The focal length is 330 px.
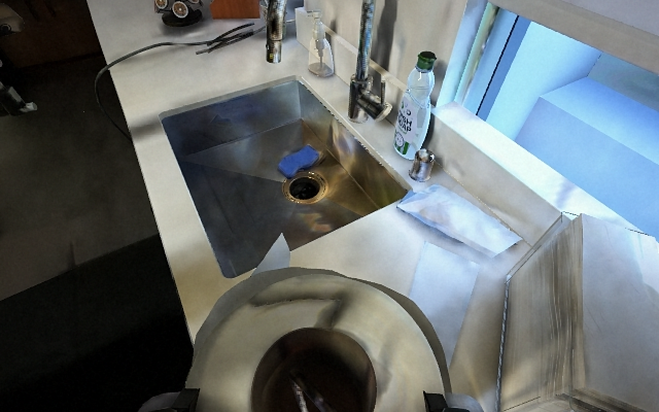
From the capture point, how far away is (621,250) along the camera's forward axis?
1.288 feet

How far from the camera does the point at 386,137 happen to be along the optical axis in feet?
2.659

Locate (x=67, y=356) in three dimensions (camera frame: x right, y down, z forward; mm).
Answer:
(-1027, 591, 1285)

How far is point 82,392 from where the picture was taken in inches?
47.54

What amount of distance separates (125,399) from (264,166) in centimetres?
101.2

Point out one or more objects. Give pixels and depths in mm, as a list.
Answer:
- clear napkin holder (548,235): 460 mm
- flat white packet (466,221): 606 mm
- dish soap bottle (413,108): 662 mm
- clear bottle (325,64): 956 mm

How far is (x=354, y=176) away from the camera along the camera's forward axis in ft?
3.082

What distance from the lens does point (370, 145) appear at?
0.791 m

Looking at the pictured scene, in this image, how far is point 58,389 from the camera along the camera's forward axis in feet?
3.980

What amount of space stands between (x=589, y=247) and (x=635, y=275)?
50 millimetres

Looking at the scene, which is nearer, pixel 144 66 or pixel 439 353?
pixel 439 353

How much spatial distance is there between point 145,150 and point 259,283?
0.748 metres

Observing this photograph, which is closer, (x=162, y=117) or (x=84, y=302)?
(x=162, y=117)

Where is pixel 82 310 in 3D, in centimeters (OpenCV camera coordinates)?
(-105.5, 44.7, 140.4)

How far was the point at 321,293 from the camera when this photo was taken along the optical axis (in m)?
0.146

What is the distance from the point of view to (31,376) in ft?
4.069

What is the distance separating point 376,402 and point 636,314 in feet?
1.271

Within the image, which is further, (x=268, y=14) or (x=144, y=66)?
(x=144, y=66)
